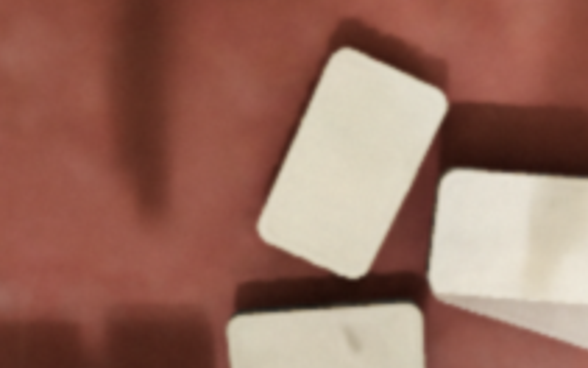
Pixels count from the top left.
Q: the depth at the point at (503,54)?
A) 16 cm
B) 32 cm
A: A
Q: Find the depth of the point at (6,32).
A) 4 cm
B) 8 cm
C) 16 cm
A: C
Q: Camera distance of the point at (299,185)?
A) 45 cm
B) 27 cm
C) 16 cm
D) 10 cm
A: C
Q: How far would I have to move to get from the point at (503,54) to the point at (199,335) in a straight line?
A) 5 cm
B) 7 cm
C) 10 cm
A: C
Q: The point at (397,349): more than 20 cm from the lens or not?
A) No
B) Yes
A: A
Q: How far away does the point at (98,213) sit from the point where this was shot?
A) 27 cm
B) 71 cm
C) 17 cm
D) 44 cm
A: C
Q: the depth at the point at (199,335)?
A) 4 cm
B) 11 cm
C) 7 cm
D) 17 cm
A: D
